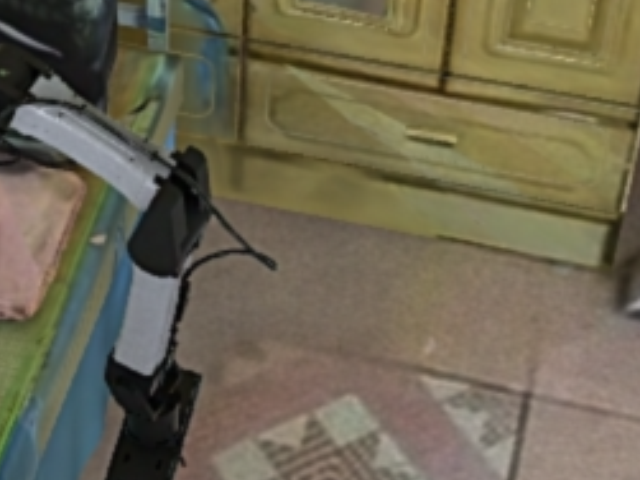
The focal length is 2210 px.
Give me the longest visible dimension of the yellow wardrobe drawer at <567, 167>.
(a) 3.9 ft (b) 2.0 ft
b
Guess how far the yellow wardrobe drawer at <567, 167> is from the lens.
(a) 20.2 ft (b) 11.1 ft (c) 67.3 ft (d) 36.9 ft
b
